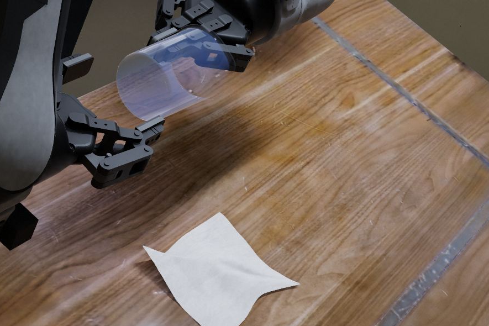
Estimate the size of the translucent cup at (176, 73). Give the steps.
True span ≈ 11.8 cm
Opposite edges: (122, 101), (227, 48)
Apparent span = √((227 − 122)² + (101 − 48)²) = 118 px
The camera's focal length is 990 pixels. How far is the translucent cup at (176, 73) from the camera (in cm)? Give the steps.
Distance from the camera = focal length × true span ÷ apparent span = 990 × 11.8 ÷ 118 = 99.0 cm
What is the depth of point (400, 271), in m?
1.27
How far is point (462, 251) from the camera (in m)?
1.36
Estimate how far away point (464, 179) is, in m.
1.49
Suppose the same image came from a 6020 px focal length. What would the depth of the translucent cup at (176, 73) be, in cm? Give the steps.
Distance from the camera = focal length × true span ÷ apparent span = 6020 × 11.8 ÷ 118 = 602.0 cm
